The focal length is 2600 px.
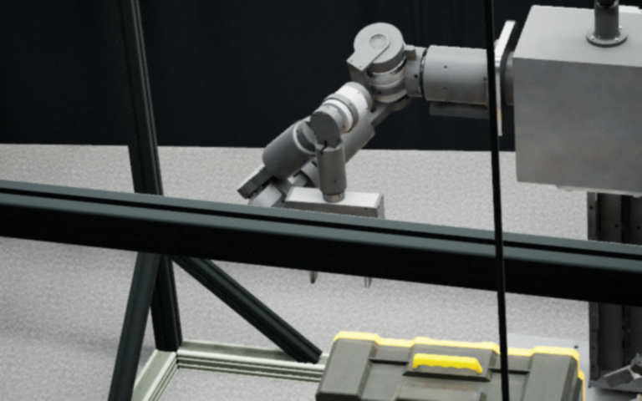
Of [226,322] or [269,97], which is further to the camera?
[269,97]

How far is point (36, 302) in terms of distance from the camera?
5924mm

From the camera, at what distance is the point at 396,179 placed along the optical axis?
6.229 metres

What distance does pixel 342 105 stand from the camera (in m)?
4.187

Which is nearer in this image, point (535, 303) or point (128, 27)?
point (128, 27)

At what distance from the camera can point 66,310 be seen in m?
5.889

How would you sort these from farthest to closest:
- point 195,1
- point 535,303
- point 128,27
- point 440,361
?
point 195,1, point 535,303, point 128,27, point 440,361

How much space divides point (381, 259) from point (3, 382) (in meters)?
2.976

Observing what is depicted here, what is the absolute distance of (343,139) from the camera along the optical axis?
443.1cm

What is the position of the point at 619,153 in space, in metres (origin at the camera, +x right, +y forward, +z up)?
(0.496, 4.334, 0.079)

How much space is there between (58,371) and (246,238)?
291.0 cm

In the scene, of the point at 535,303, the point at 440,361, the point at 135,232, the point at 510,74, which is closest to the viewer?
the point at 135,232

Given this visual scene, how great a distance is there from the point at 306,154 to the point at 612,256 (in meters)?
1.544

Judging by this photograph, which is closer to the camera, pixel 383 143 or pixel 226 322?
pixel 226 322

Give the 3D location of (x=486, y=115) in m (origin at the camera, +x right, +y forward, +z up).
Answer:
(0.282, 4.415, 0.144)

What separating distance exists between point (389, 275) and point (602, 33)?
5.099 ft

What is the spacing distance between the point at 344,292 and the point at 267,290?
178mm

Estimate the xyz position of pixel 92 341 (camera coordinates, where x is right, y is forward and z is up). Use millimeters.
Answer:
(-508, 5785, -313)

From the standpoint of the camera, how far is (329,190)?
166.77 inches

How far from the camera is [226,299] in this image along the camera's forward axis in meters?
5.533

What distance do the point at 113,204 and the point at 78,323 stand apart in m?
2.952

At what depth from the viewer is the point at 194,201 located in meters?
2.900

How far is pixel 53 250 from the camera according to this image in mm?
6089
